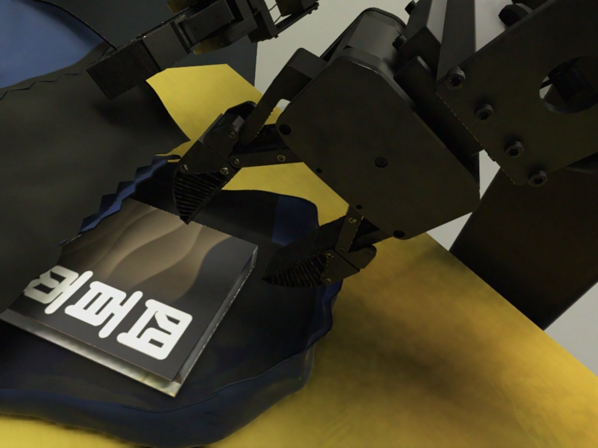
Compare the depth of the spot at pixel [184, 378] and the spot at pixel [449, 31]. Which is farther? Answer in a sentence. It's the spot at pixel [184, 378].
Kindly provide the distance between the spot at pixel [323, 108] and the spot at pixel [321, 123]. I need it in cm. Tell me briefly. 0.7 cm or so.
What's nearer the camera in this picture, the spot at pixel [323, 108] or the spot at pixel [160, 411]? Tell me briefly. Closer: the spot at pixel [323, 108]
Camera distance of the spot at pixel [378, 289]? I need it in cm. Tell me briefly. About 41.4 cm from the camera.
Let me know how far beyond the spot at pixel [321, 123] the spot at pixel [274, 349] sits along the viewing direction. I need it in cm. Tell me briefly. 19.6 cm, approximately.
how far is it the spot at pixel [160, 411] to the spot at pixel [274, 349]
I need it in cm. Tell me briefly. Somewhere around 12.4 cm.
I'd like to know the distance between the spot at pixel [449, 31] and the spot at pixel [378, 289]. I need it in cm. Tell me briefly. Somewhere around 32.9 cm.
